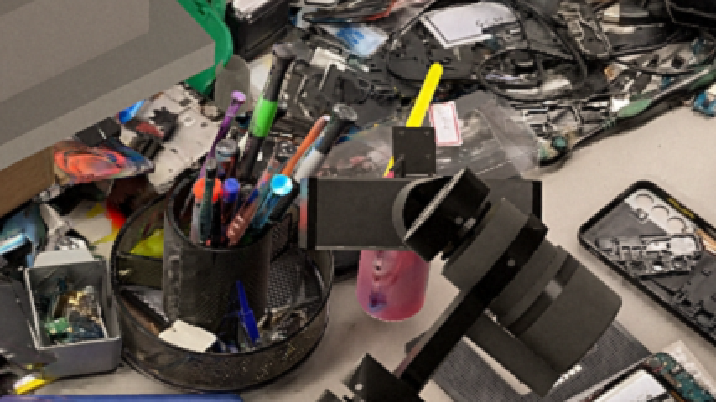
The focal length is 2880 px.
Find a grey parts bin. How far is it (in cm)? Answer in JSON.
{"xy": [91, 272], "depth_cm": 193.0}
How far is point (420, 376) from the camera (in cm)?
157.5
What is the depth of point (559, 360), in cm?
158.9
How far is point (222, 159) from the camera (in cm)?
184.6
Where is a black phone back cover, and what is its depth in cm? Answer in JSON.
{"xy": [636, 211], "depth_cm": 205.5}
